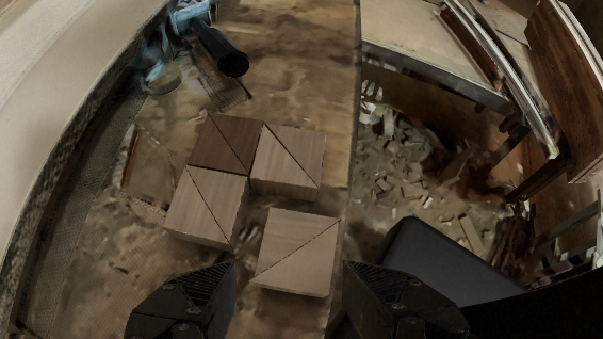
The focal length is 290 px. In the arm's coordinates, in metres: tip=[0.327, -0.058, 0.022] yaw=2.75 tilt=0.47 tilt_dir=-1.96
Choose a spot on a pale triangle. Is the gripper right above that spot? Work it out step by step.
Pale triangle: pixel (275, 243)
Spot straight below the gripper: (288, 284)
Gap right in the picture ≈ -0.008 m
Gap up in the picture ≈ 0.027 m
Picture right, in the arm's axes = (cos(yaw), sin(yaw)) = (cos(2.75), sin(2.75)) = (-0.924, 0.382)
Picture up, in the arm's axes = (-sin(yaw), cos(yaw)) = (-0.382, -0.924)
Move = gap right * picture right + gap up * picture up = -0.008 * (-0.924, 0.382) + 0.027 * (-0.382, -0.924) = (-0.003, -0.028) m
Target = tip + move = (0.327, -0.058) + (-0.003, -0.028) = (0.324, -0.086) m
Distance to move = sqrt((-0.003)^2 + (-0.028)^2) = 0.028 m
Lined up (within 0.02 m)? 0.028 >= 0.02, so no
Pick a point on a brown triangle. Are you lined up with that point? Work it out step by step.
Brown triangle: pixel (243, 129)
Spot straight below the gripper: (288, 284)
Gap right in the picture ≈ -0.034 m
Gap up in the picture ≈ 0.118 m
Picture right, in the arm's axes = (cos(yaw), sin(yaw)) = (cos(2.75), sin(2.75)) = (-0.924, 0.382)
Picture up, in the arm's axes = (-sin(yaw), cos(yaw)) = (-0.382, -0.924)
Move = gap right * picture right + gap up * picture up = -0.034 * (-0.924, 0.382) + 0.118 * (-0.382, -0.924) = (-0.014, -0.122) m
Target = tip + move = (0.327, -0.058) + (-0.014, -0.122) = (0.313, -0.180) m
Distance to move = sqrt((-0.014)^2 + (-0.122)^2) = 0.123 m
Lined up (within 0.02 m)? 0.123 >= 0.02, so no
